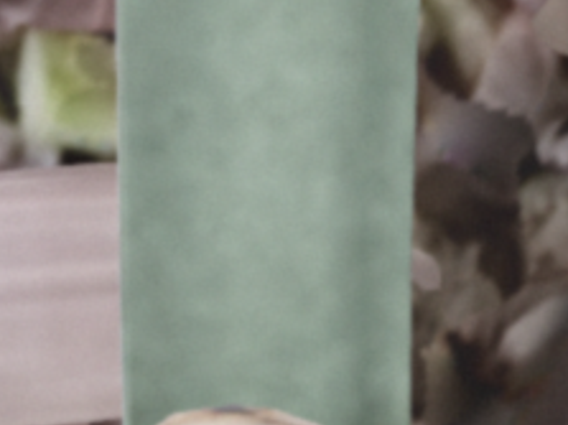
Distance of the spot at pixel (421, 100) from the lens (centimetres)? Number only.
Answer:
34.5
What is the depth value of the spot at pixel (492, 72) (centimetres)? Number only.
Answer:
34.9
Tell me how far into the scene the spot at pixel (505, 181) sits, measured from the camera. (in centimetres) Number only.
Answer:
35.7
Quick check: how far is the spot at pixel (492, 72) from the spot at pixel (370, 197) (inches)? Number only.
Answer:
7.1
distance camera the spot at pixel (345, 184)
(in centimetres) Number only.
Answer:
17.3
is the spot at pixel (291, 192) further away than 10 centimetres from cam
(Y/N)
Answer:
Y.
